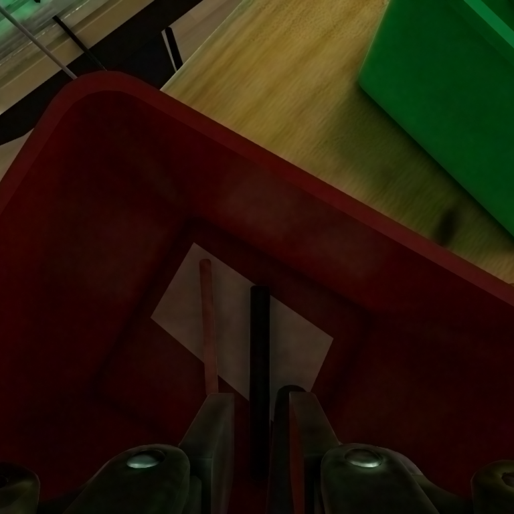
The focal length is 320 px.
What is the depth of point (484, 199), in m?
0.165
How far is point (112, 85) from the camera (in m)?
0.074
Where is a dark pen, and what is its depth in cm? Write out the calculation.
Pixel: (258, 314)
Opposite edges: (259, 285), (259, 481)
Apparent size = 481 - 285 = 196 px
True size ≈ 8.8 cm
Distance from the camera = focal length × true size / apparent size = 320 × 8.8 / 196 = 14.4 cm
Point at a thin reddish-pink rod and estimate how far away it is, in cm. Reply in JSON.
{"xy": [209, 323], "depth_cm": 15.4}
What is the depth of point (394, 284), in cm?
10.3
